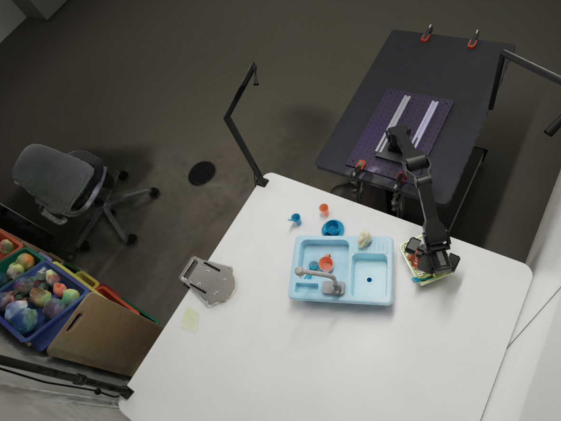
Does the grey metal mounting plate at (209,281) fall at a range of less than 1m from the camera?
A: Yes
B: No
B: No
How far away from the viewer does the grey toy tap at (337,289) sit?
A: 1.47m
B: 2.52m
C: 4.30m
A: 1.47m
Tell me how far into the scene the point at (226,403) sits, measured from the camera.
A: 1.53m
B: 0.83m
A: 1.53m
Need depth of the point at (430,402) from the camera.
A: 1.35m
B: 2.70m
A: 1.35m
